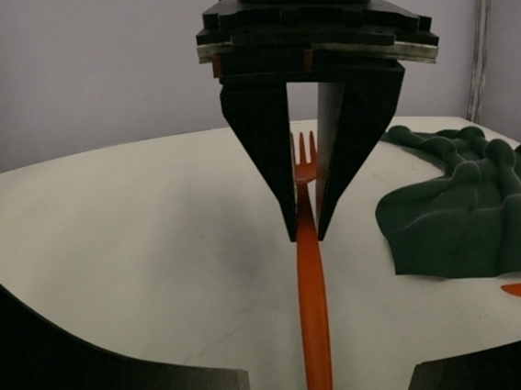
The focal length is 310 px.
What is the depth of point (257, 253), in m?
0.222
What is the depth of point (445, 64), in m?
0.627
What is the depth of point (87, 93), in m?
0.457
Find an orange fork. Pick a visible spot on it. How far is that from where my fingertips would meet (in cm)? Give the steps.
Where the fingertips would meet: at (334, 362), depth ≈ 7.2 cm
Orange fork: at (315, 369), depth ≈ 9.5 cm
Ahead = object depth - fingertip depth = 9.5 - 7.2 = 2.3 cm
Right of the fingertips ≈ -0.3 cm
Down from the fingertips ≈ 1.5 cm
Straight-line distance = √(ahead² + right² + down²) = √(2.3² + (-0.3)² + 1.5²) = 2.8 cm
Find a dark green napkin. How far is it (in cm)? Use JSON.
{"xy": [441, 216], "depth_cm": 23.9}
